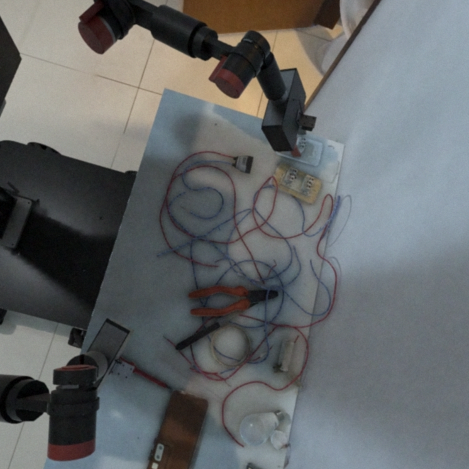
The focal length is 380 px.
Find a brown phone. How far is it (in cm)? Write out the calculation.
Location: (184, 438)
Edges: (157, 433), (196, 445)
Size in the image = sqrt((196 - 157)**2 + (445 - 433)**2) = 41 px
Actual size ~ 8.1 cm
Distance from the camera = focal length * actual size / size in the image = 380 * 8.1 / 41 = 75.1 cm
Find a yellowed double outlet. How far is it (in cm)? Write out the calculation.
Location: (302, 183)
Edges: (274, 173), (318, 194)
Size in the image = sqrt((318 - 274)**2 + (194 - 173)**2) = 49 px
Actual size ~ 11.5 cm
Distance from the camera = focal length * actual size / size in the image = 380 * 11.5 / 49 = 89.2 cm
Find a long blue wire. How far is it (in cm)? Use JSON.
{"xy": [282, 288], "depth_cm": 82.9}
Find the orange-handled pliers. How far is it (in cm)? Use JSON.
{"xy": [257, 295], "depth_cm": 82.0}
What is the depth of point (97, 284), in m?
1.253
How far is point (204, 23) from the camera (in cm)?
65.9
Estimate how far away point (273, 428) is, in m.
0.748
